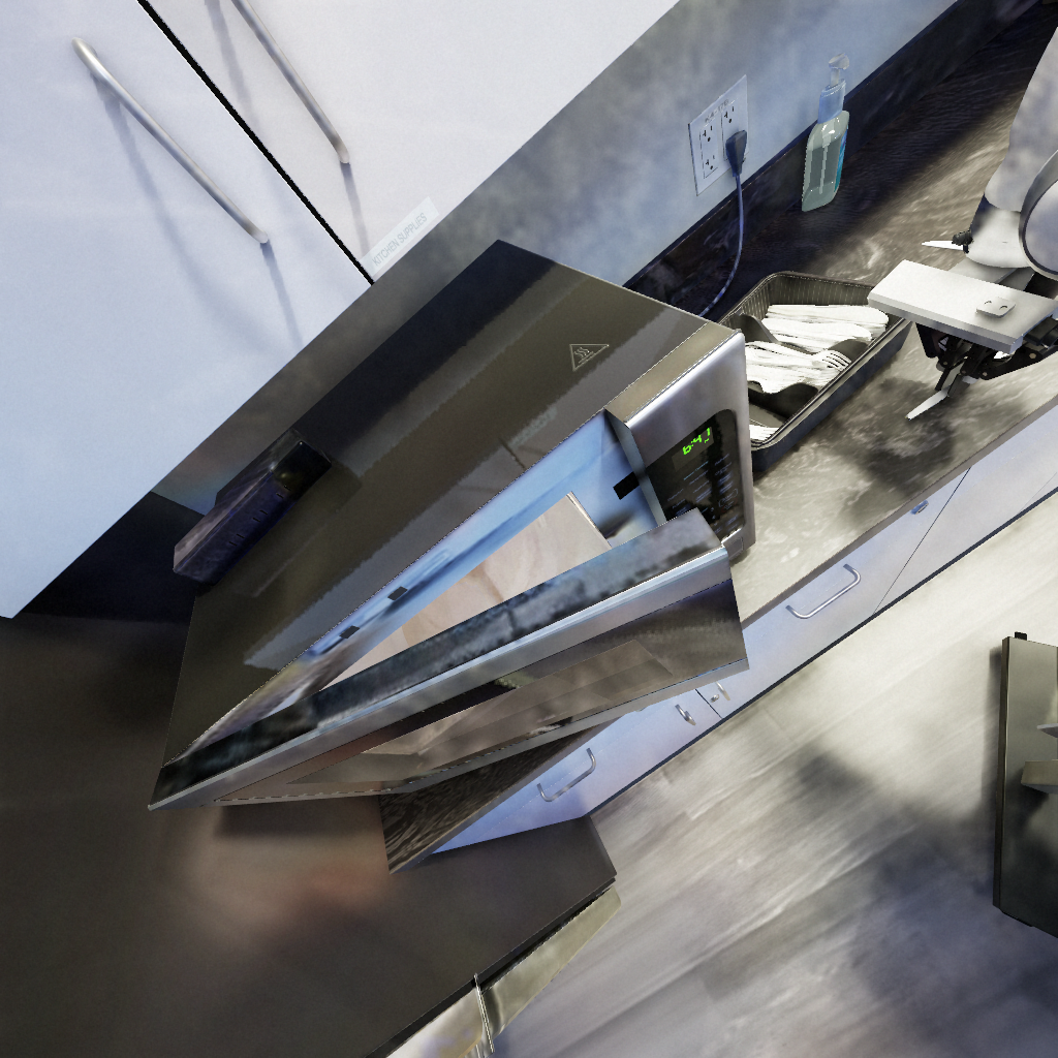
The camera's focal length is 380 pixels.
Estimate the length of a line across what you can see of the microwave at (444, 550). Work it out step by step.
True size ≈ 62.7 cm
Edge pixels: (427, 302), (460, 773)
Apparent size = √((460 − 427)² + (773 − 302)²) = 472 px
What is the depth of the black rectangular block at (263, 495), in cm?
43.1
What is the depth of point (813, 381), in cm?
56.6
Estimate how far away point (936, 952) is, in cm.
79.4
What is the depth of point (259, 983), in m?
0.373
